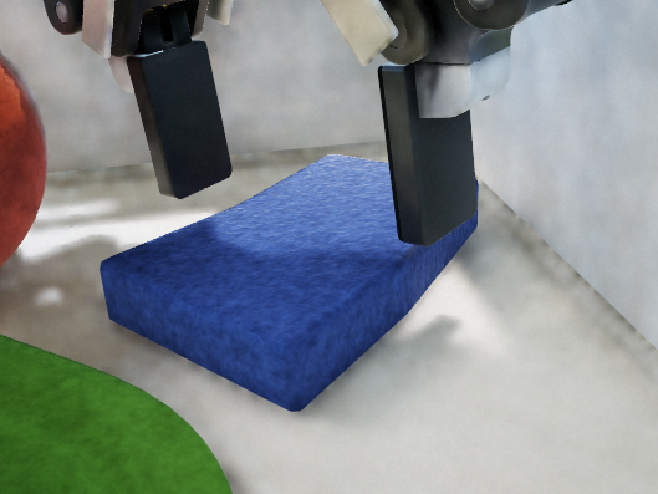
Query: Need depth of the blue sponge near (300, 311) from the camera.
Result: about 0.157 m
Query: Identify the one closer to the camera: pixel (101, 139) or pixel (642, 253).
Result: pixel (642, 253)
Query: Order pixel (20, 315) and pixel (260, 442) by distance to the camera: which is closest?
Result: pixel (260, 442)
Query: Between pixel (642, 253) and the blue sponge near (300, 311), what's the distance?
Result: about 0.070 m
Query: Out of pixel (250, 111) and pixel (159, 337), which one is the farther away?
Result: pixel (250, 111)
